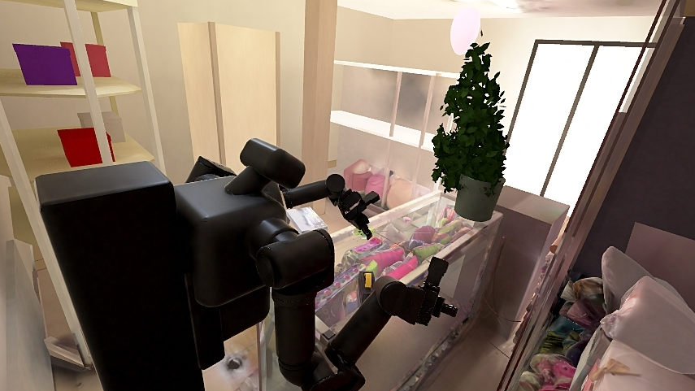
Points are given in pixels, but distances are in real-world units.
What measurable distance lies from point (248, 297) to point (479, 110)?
1.407 metres

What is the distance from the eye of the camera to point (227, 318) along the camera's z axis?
734 mm

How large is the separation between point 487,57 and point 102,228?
167.0 centimetres

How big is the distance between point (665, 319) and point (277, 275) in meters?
0.727

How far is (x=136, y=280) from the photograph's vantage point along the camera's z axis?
57.4cm

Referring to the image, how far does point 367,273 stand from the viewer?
113.8 centimetres

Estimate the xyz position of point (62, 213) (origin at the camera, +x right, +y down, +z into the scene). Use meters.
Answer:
(-0.422, 0.027, 0.465)

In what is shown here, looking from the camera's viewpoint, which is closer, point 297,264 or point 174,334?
point 297,264

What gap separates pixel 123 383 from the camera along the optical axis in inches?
24.76

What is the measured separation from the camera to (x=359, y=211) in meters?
1.287

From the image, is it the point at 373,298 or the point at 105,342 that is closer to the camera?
the point at 105,342

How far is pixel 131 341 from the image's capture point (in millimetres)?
608

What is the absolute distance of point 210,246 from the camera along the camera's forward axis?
59.7 cm

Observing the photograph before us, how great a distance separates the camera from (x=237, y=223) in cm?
62.8

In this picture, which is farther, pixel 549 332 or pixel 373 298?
pixel 549 332

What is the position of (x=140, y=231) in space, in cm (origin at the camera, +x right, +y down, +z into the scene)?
(-36.3, 6.3, 54.9)

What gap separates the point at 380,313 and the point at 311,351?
0.592ft

